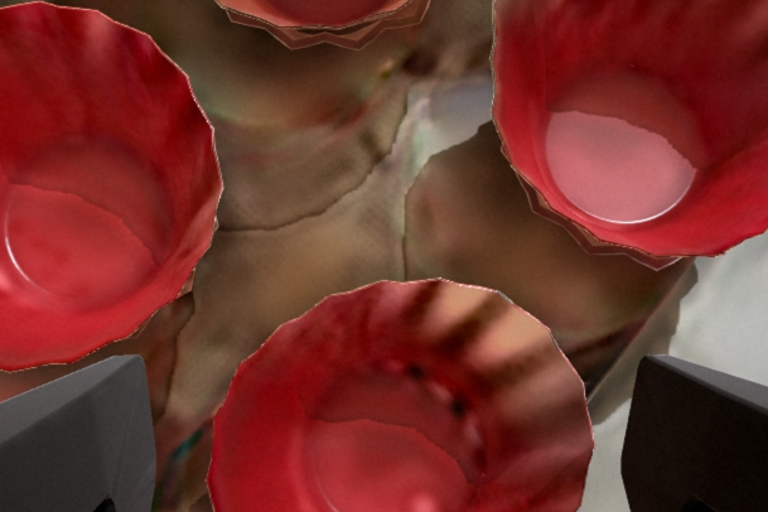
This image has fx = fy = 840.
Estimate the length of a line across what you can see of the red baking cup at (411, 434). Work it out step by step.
True size ≈ 4.2 cm
Opposite edges: (212, 434), (593, 434)
Size in the image = 593 - 212 = 381 px
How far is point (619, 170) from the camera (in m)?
0.12
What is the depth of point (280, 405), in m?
0.10
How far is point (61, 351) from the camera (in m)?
0.10
